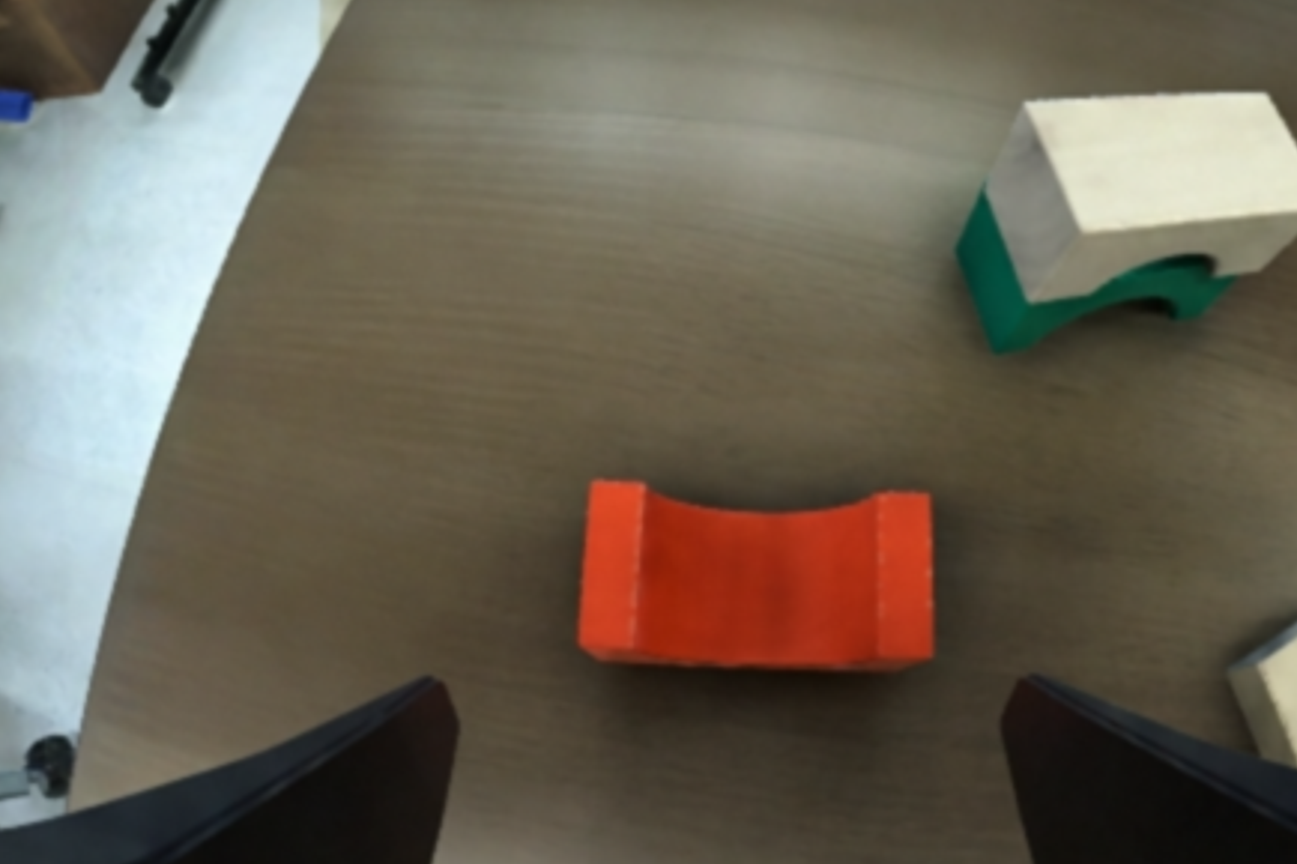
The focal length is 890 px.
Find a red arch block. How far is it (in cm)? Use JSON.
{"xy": [757, 569], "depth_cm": 16.7}
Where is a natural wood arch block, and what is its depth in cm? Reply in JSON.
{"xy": [1169, 153], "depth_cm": 14.5}
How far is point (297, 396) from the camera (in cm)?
19.2
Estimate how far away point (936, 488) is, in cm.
18.4
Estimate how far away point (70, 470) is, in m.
0.911
